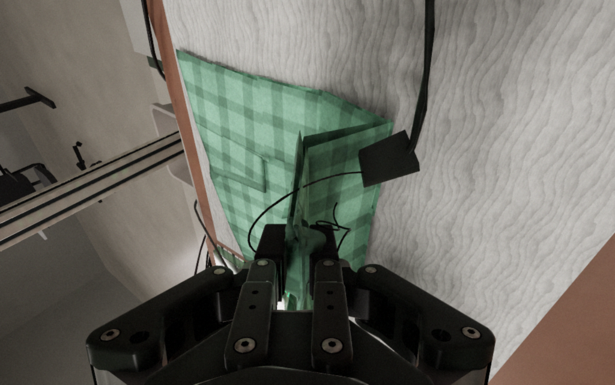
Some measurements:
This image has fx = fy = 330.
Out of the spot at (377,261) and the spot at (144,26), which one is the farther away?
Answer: spot at (144,26)
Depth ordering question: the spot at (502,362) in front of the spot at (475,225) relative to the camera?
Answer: No.
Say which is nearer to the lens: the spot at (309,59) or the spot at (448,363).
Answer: spot at (448,363)
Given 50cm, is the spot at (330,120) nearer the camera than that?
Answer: Yes.
